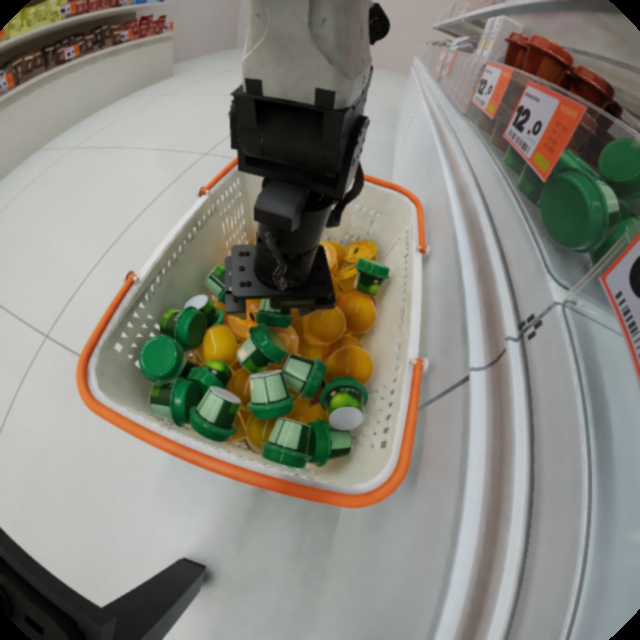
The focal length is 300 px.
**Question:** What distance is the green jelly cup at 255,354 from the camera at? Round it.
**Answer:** approximately 35 centimetres

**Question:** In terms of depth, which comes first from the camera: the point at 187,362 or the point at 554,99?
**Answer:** the point at 554,99

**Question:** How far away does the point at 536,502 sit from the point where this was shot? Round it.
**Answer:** approximately 10 centimetres

